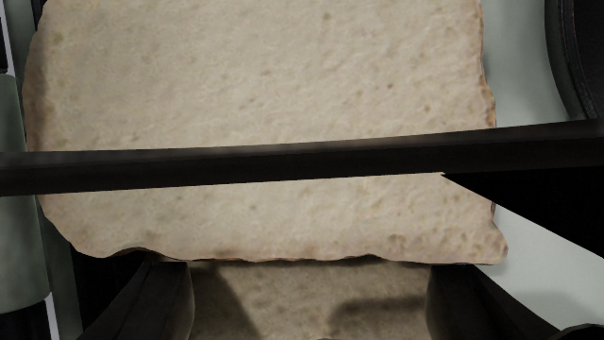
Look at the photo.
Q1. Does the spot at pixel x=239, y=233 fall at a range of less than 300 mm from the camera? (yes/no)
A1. yes

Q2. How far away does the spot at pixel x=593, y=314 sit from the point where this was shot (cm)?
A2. 16.9 cm

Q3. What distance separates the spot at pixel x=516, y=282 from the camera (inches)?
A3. 6.6 in

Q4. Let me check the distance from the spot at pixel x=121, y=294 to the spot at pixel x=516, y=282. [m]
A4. 0.131 m

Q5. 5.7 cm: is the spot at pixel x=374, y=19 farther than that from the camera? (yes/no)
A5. yes

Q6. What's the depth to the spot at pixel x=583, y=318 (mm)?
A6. 169 mm

